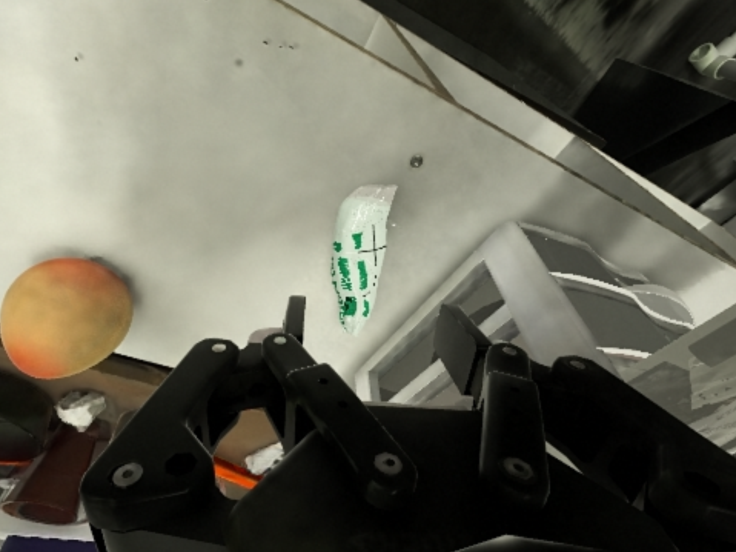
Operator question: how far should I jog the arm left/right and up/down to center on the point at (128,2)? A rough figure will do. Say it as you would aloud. left eleven centimetres, up thirteen centimetres
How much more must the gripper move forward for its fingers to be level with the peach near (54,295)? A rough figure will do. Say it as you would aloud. six centimetres
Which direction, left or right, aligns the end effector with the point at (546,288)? right
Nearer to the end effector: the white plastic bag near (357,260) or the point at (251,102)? the white plastic bag near (357,260)
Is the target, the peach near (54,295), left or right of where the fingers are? left
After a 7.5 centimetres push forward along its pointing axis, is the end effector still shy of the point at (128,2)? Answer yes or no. no
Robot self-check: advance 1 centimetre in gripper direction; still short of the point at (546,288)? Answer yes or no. yes
